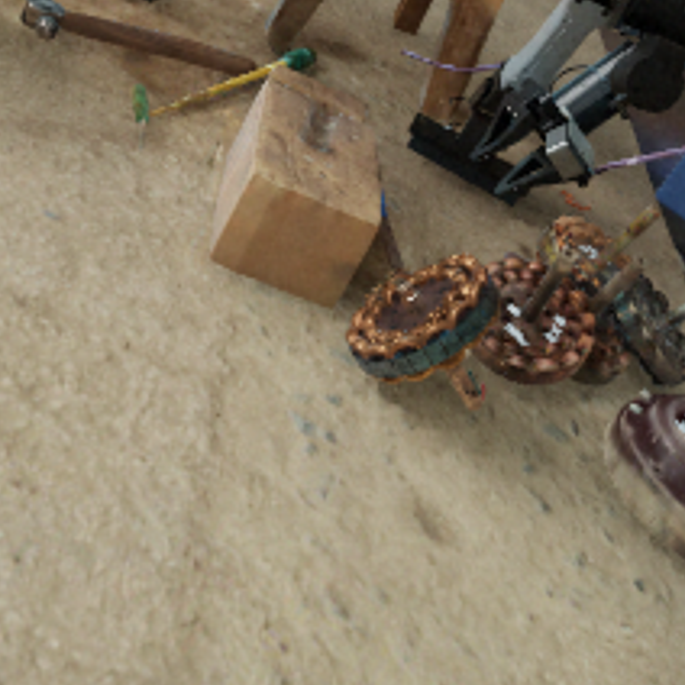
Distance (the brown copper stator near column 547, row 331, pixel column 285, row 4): 0.70 meters
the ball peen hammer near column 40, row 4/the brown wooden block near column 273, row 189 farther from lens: the ball peen hammer
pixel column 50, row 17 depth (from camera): 1.44 meters
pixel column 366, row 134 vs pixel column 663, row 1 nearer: pixel column 663, row 1
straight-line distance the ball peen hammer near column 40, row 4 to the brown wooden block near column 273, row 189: 0.50 meters
